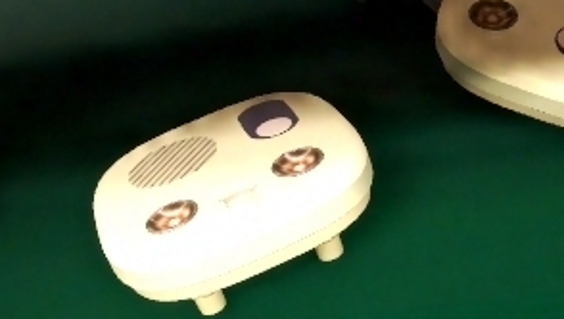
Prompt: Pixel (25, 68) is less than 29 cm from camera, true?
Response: no

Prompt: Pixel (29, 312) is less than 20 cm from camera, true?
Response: no

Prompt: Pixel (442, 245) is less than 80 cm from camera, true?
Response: yes

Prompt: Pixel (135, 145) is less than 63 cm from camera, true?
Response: yes

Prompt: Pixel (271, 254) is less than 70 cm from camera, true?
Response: yes

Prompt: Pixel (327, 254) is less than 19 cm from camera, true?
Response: no

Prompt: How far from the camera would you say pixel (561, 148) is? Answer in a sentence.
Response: In camera coordinates, pixel (561, 148) has a depth of 37.7 cm.

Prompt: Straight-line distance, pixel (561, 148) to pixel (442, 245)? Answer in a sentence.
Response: The vector from pixel (561, 148) to pixel (442, 245) has a length of 6.8 cm.

